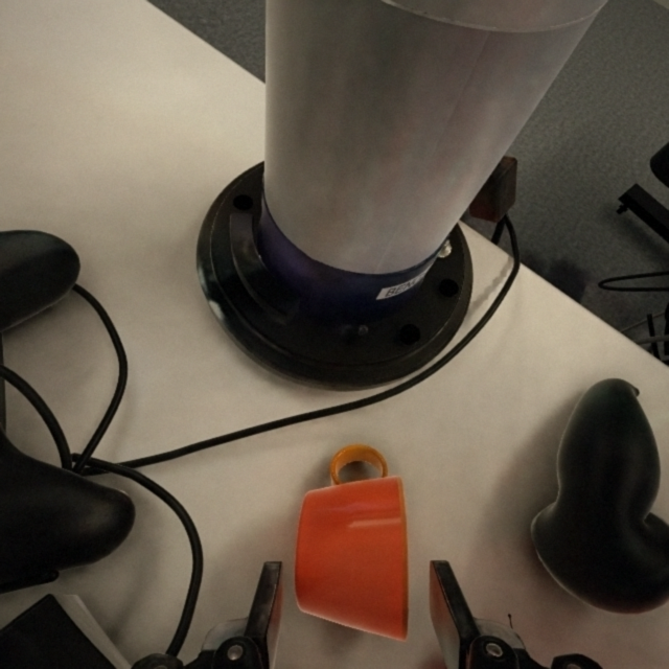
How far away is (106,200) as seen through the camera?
0.250m

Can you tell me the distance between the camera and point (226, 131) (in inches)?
11.25

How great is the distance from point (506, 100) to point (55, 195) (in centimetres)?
25.0

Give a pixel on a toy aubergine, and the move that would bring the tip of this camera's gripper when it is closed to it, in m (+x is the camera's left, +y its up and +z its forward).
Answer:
(605, 536), offset (-0.104, 0.010, 0.012)

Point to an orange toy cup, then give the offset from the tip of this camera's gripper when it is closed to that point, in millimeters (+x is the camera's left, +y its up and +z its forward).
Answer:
(364, 578), offset (-3, 9, -16)

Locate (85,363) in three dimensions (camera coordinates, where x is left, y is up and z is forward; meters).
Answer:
(0.125, -0.014, 0.211)

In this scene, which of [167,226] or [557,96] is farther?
[557,96]

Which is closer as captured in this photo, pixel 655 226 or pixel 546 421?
pixel 546 421

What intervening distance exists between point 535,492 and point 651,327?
1.136 ft

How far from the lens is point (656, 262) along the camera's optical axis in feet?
4.280

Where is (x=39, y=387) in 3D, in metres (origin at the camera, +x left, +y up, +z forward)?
(0.143, -0.026, 0.203)

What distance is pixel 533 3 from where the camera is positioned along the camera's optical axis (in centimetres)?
8.6

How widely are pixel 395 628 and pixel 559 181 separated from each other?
5.119 ft

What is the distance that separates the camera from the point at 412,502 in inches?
8.16

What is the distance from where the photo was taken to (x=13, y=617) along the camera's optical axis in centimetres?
16.8

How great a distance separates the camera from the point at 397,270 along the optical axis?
183 millimetres

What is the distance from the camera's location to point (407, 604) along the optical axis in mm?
141

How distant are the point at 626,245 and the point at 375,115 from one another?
4.995 feet

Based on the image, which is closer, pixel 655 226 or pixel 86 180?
pixel 86 180
